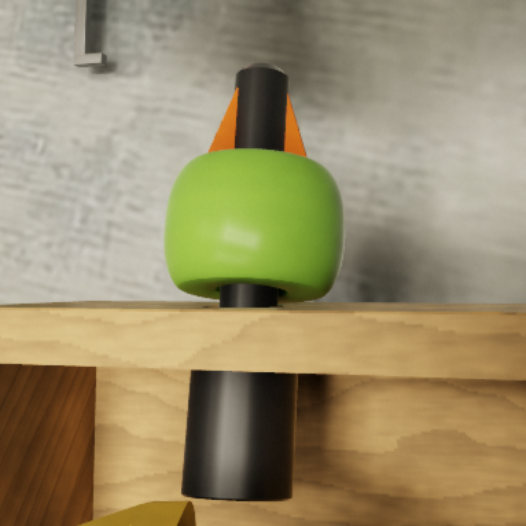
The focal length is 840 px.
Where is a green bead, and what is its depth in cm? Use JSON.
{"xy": [291, 245], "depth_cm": 12.1}
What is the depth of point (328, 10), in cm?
21.2
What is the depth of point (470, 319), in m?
0.103
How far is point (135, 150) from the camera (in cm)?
22.4
